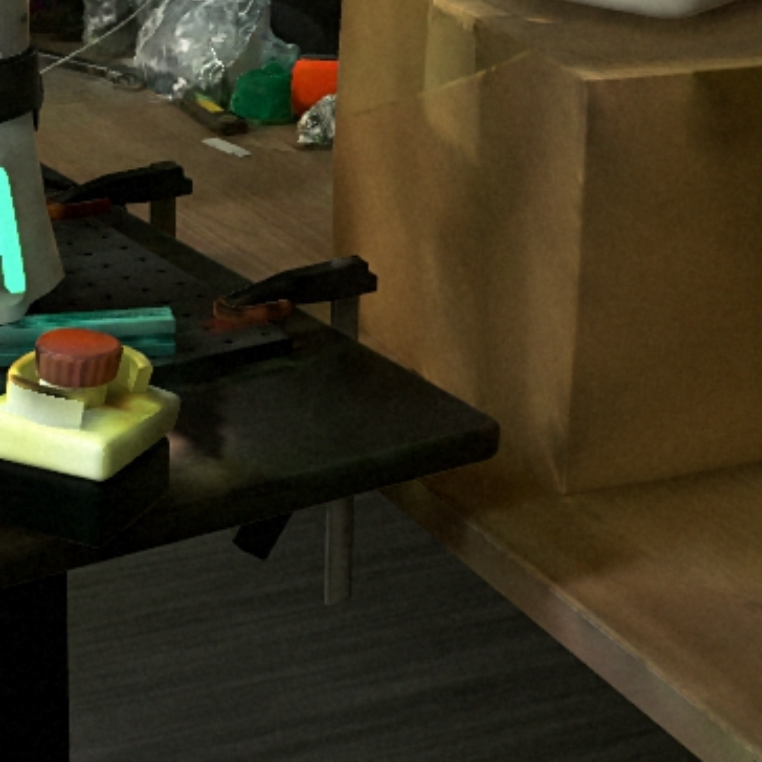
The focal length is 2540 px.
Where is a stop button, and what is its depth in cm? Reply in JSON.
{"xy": [105, 415], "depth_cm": 125.1}
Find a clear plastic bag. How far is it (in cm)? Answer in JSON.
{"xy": [170, 51], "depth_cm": 231.1}
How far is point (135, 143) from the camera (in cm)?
218.0
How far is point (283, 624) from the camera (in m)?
2.850
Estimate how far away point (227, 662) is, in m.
2.761
